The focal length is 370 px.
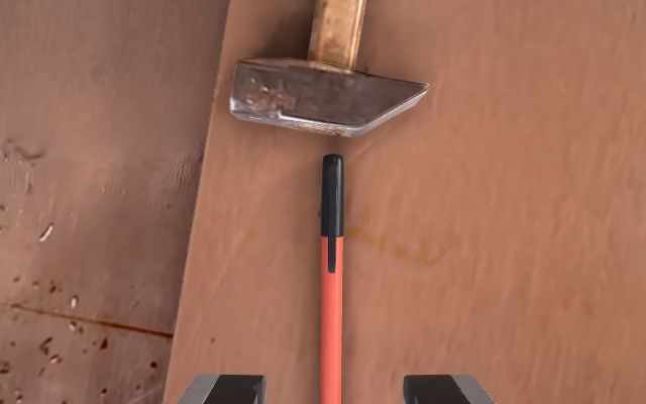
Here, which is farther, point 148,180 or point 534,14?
point 148,180

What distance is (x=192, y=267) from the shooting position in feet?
0.549

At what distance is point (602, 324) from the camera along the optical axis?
0.170m

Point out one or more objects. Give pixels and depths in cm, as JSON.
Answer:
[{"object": "hammer", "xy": [283, 87], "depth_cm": 14.6}, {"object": "writing implement", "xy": [329, 314], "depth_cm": 16.1}]

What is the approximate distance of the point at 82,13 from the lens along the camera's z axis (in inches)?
8.14

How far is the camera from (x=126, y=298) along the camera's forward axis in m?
0.208

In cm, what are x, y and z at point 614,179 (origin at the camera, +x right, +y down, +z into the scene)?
(13.2, -1.0, 16.9)

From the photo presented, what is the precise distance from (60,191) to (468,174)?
21.6 cm

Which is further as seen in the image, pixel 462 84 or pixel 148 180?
pixel 148 180

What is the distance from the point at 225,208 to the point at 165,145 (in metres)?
0.069

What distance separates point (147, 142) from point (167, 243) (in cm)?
5.7

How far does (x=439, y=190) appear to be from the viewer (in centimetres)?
16.8

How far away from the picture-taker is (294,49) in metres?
0.166

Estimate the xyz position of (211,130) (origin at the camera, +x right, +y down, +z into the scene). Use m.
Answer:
(-0.050, -0.032, 0.166)

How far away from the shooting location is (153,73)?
207 mm

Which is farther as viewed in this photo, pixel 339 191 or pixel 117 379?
pixel 117 379

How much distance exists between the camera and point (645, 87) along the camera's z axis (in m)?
0.169

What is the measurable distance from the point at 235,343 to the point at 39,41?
0.197 m
